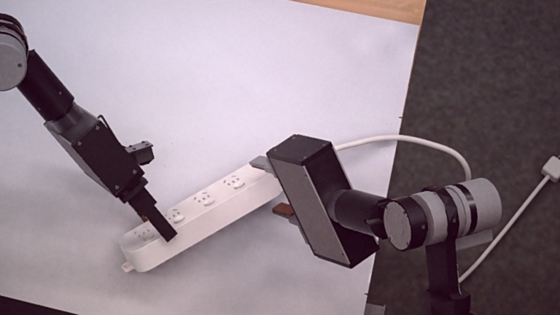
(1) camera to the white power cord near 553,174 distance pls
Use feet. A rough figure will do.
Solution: 9
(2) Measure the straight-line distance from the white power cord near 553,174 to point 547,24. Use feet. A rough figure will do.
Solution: 1
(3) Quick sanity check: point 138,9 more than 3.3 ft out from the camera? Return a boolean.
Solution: True
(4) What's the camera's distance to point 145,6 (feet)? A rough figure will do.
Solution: 7
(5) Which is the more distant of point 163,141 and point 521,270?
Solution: point 521,270
